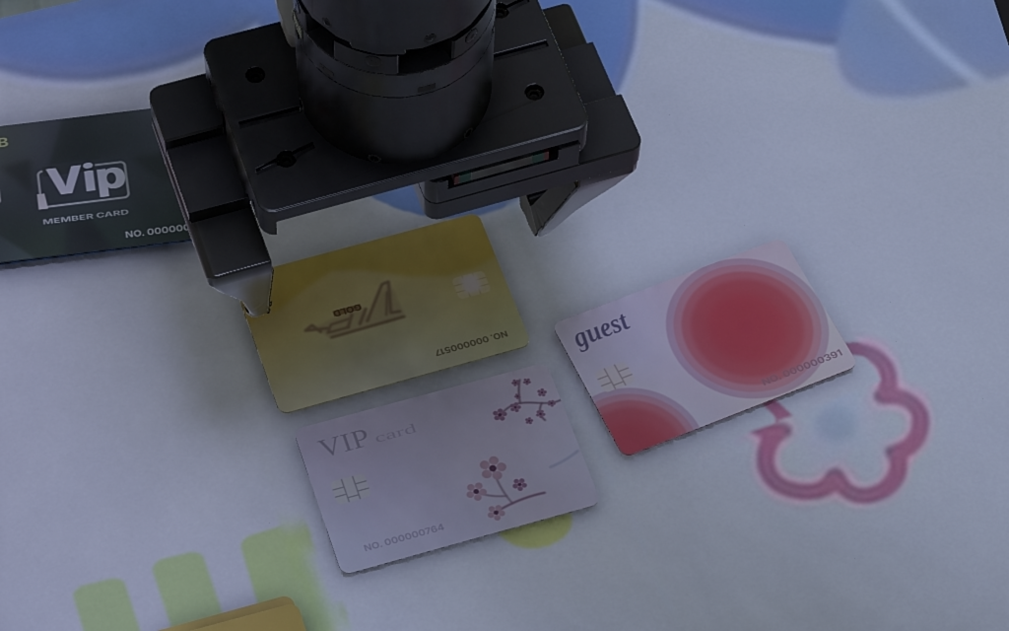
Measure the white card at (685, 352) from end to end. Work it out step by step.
Real span ≈ 8.6 cm
Endpoints: (587, 391), (819, 300)
Span in pixels = sqrt((819 - 587)^2 + (391 - 300)^2) = 249 px
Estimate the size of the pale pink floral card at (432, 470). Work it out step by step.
Real span ≈ 8.6 cm
Endpoints: (317, 503), (573, 432)
Span in pixels = sqrt((573 - 317)^2 + (503 - 432)^2) = 266 px
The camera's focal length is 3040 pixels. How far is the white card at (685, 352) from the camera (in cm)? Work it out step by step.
Depth = focal length * real span / span in pixels = 3040 * 8.6 / 249 = 105.0 cm
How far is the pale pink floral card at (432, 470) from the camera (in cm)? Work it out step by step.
Depth = focal length * real span / span in pixels = 3040 * 8.6 / 266 = 98.3 cm
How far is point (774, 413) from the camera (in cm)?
98.8
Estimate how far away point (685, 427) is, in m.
0.981
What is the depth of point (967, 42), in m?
1.070
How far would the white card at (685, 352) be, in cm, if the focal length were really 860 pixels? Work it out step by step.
Depth = focal length * real span / span in pixels = 860 * 8.6 / 249 = 29.7 cm
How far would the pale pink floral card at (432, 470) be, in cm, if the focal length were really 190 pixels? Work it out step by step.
Depth = focal length * real span / span in pixels = 190 * 8.6 / 266 = 6.1 cm
